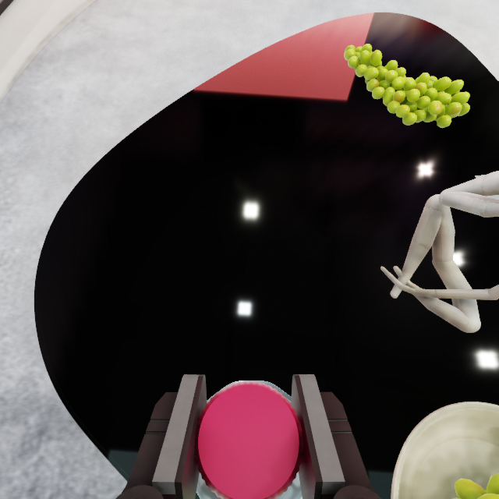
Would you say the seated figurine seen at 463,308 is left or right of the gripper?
right
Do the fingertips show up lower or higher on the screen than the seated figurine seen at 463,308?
lower
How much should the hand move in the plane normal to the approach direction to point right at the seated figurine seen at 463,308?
243 millimeters right, 106 millimeters down
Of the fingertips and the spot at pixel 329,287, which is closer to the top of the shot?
the spot at pixel 329,287
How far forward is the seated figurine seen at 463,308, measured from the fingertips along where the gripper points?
247 millimeters
